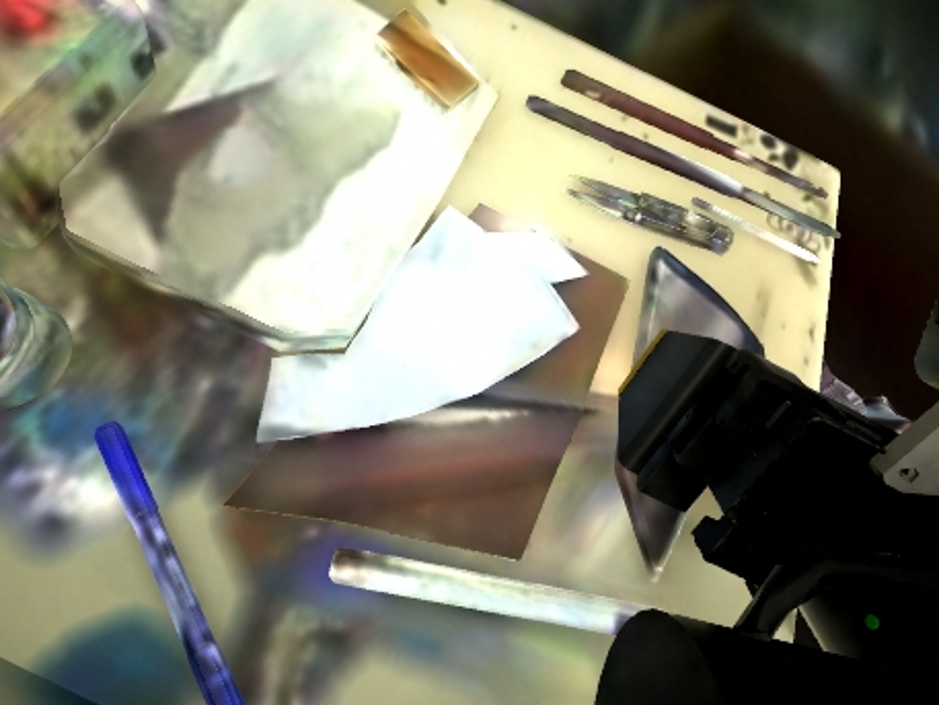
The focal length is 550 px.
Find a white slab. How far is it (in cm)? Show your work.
Position in the image: (331, 136)
Endpoints: (150, 82), (431, 214)
Size in the image = √((431 - 150)² + (214 - 82)²) = 310 px
Real size ≈ 16.5 cm
Distance from the camera = focal length × real size / size in the image = 550 × 16.5 / 310 = 29.3 cm
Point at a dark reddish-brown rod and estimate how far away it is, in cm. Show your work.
Position in the image: (615, 97)
Endpoints: (563, 75), (827, 195)
Size in the image = √((827 - 563)² + (195 - 75)²) = 290 px
Real size ≈ 21.1 cm
Distance from the camera = focal length × real size / size in the image = 550 × 21.1 / 290 = 40.0 cm
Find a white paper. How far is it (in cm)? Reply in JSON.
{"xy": [405, 348], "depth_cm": 26.9}
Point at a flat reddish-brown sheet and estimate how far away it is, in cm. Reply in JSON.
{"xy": [492, 488], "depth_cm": 26.7}
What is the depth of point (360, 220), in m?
0.285
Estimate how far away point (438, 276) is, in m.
0.287
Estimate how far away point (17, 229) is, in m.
0.253
